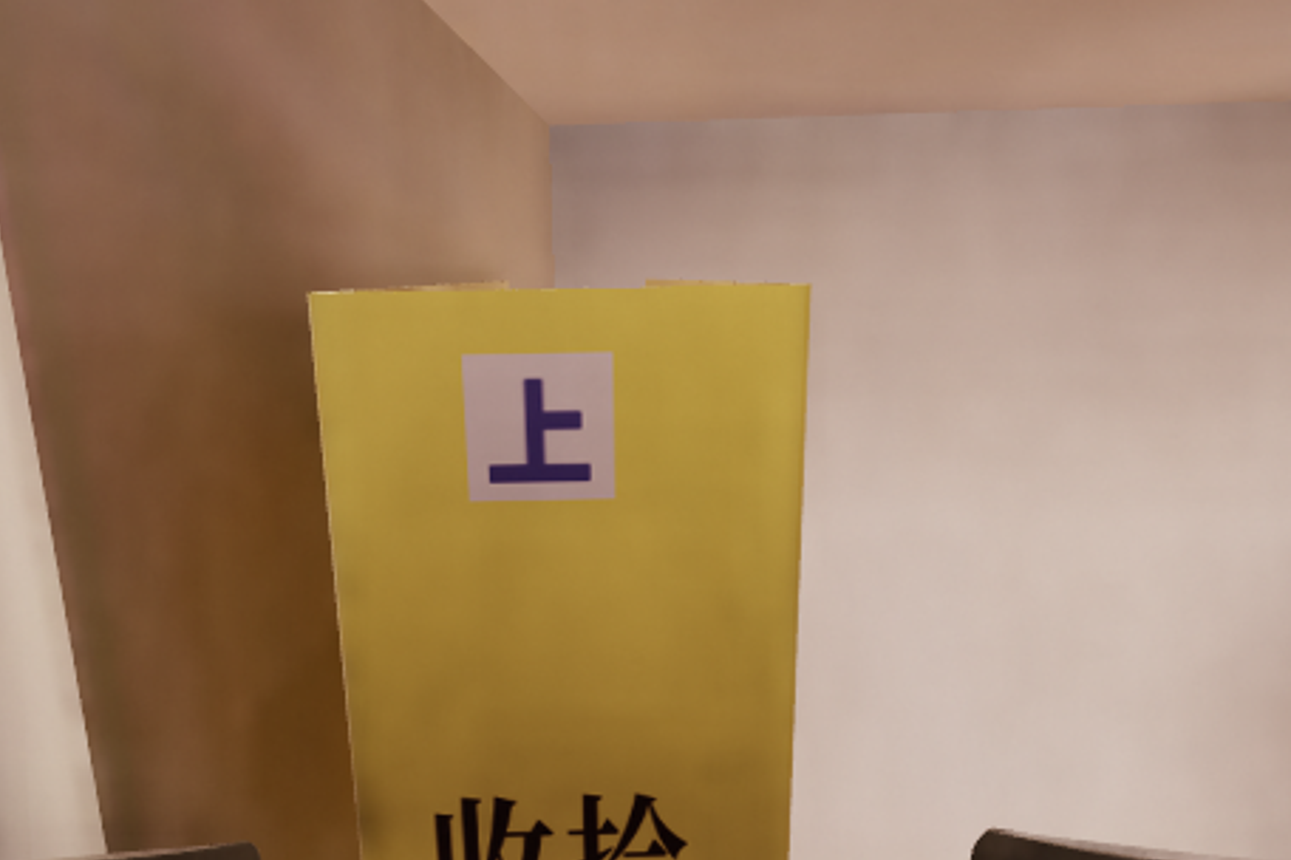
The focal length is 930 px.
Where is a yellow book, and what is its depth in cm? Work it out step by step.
Pixel: (530, 536)
Endpoints: (351, 762), (792, 762)
Size in pixels = 792 − 351 = 441 px
True size ≈ 3.6 cm
Distance = focal length × true size / size in pixels = 930 × 3.6 / 441 = 7.6 cm
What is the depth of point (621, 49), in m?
0.211
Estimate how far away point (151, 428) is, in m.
0.087
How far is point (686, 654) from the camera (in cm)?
7.4
